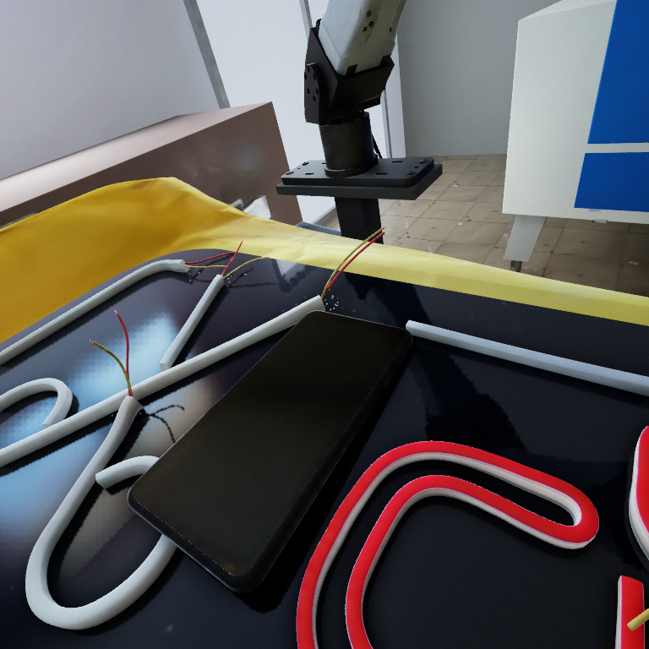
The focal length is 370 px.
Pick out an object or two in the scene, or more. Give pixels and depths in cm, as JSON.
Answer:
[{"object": "black phone", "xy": [242, 453], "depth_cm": 17.8}]

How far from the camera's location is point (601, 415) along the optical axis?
172mm

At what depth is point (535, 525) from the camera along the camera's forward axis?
0.136 meters

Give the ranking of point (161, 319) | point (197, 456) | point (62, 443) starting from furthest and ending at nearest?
point (161, 319) > point (62, 443) > point (197, 456)

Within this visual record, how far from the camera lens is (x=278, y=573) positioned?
0.488 ft

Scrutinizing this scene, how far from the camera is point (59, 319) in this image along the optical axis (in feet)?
1.126

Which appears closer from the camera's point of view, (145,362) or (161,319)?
(145,362)

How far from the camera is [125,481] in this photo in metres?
0.199

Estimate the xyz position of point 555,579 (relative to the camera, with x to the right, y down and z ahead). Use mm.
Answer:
(80, 88, 129)

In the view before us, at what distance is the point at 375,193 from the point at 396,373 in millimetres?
290

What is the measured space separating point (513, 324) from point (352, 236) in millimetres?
332

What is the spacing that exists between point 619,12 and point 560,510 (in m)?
1.539

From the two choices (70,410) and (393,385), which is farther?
(70,410)

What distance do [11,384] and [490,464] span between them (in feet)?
1.121

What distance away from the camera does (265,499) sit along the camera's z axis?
0.157 meters

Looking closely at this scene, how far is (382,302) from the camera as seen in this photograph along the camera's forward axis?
0.273m

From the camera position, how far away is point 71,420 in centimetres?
23.3

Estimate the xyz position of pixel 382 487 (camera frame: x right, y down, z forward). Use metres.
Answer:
(0.026, 0.073, 0.167)
